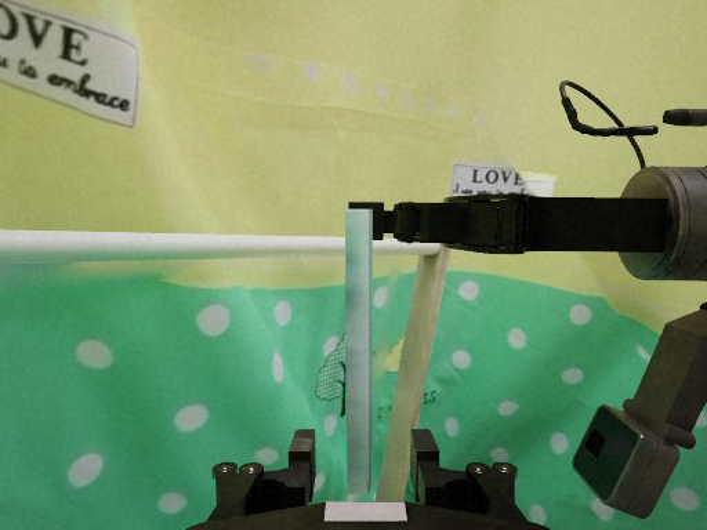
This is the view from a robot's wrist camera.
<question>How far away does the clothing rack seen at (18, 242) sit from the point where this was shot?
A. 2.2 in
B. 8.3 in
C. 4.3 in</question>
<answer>B.</answer>
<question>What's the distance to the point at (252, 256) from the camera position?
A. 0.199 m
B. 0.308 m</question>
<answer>B.</answer>
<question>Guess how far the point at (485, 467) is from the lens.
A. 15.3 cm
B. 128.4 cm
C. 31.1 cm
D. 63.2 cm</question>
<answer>A.</answer>
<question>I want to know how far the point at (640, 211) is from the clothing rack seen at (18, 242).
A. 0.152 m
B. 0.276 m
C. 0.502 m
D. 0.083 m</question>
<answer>B.</answer>
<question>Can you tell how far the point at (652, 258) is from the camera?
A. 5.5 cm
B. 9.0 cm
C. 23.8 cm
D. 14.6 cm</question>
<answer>C.</answer>
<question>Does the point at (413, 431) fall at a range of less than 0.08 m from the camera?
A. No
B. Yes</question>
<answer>A.</answer>
